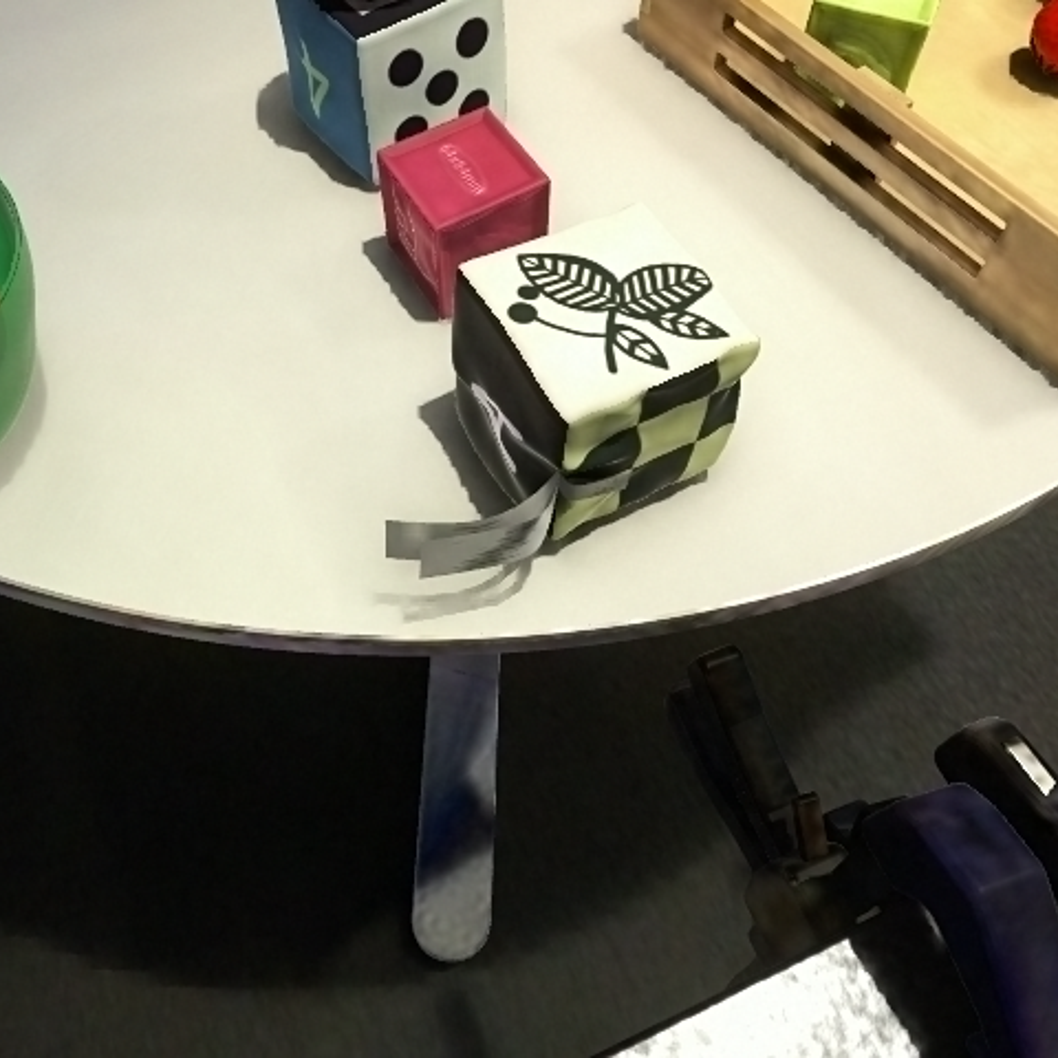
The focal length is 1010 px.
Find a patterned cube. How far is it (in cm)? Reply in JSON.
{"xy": [585, 349], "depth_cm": 32.6}
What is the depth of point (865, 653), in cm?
116.1
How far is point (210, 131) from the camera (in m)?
0.513
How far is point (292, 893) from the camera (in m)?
1.036
